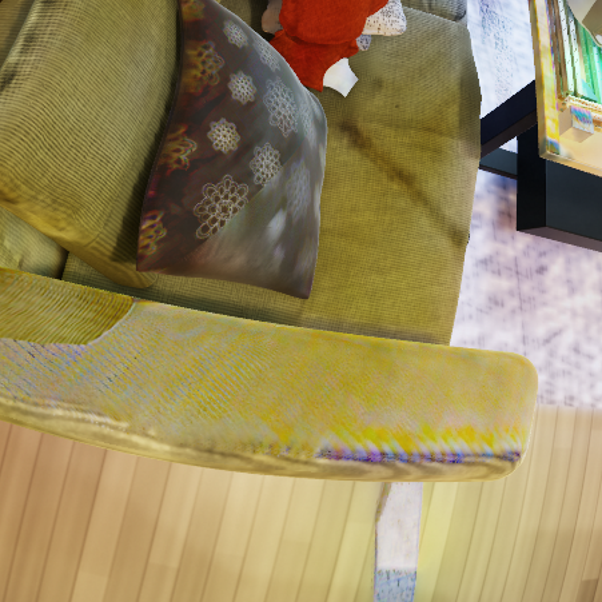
<question>distance from camera to the point at (115, 275)?</question>
<answer>Approx. 967 millimeters.</answer>
<question>Are the camera and the dark flower pillow located at (198, 215) less than 2000 millimeters apart? Write 1 for yes and 0 for no.</question>
<answer>1</answer>
<question>Is the point at (338, 258) located more distant from the camera compared to the point at (7, 123)? Write 1 for yes and 0 for no.</question>
<answer>1</answer>
